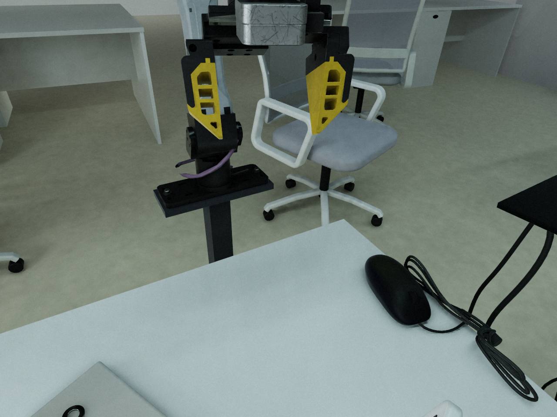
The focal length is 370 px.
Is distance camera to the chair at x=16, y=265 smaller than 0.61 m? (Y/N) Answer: N
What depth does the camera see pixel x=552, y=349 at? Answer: about 1.32 m
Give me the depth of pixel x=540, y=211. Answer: about 0.42 m
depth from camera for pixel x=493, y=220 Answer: about 1.96 m
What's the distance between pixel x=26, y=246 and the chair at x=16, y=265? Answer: about 0.19 m
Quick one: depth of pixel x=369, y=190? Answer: about 2.18 m
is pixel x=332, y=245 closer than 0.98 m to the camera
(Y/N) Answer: Y
